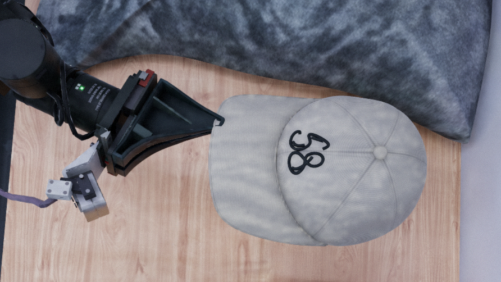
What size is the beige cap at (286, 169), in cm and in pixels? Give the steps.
True size ≈ 25.5 cm
Edges: (208, 168), (426, 173)
Size in the image = √((426 − 208)² + (173 − 168)²) = 218 px
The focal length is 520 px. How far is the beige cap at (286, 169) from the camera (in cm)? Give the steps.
Depth = focal length × true size / size in the image = 520 × 25.5 / 218 = 60.8 cm
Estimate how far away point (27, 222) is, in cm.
79.4
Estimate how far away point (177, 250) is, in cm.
80.7
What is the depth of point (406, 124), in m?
0.610
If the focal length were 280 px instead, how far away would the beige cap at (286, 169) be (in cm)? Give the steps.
Depth = focal length × true size / size in the image = 280 × 25.5 / 218 = 32.8 cm
